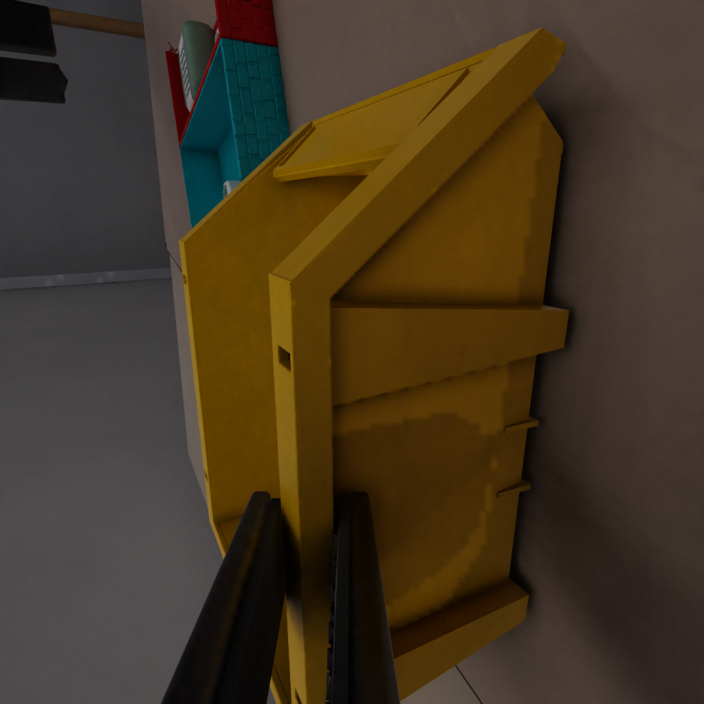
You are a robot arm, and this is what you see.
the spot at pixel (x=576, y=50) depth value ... 106 mm
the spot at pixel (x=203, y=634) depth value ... 66 mm
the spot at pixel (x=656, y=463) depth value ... 104 mm
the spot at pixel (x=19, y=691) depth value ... 491 mm
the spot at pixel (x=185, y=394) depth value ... 754 mm
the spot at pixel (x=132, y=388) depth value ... 1037 mm
